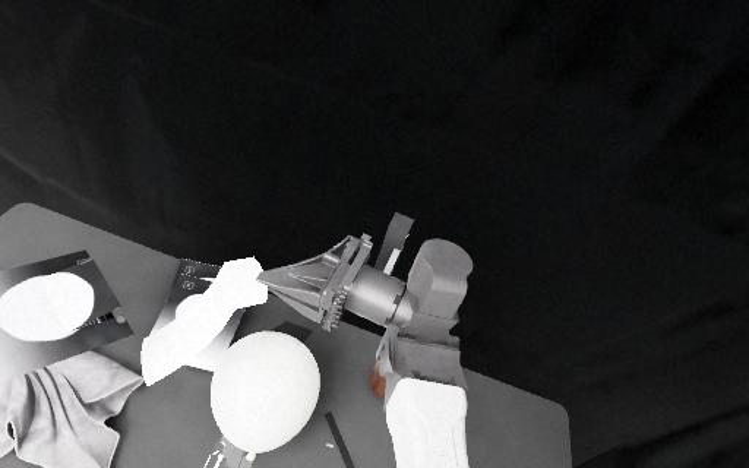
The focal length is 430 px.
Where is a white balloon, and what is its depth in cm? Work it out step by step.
Position in the image: (280, 370)
Opposite edges: (221, 358), (309, 418)
Apparent size = √((309 - 221)² + (418 - 358)²) = 107 px
True size ≈ 15.9 cm
Distance from the camera = focal length · true size / apparent size = 430 · 15.9 / 107 = 63.9 cm
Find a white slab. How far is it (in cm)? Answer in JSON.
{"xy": [220, 294], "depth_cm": 49.0}
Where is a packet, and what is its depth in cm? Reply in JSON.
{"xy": [51, 291], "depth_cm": 46.2}
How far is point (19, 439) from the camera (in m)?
0.610
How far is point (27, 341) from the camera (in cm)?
42.1
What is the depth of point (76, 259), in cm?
50.3
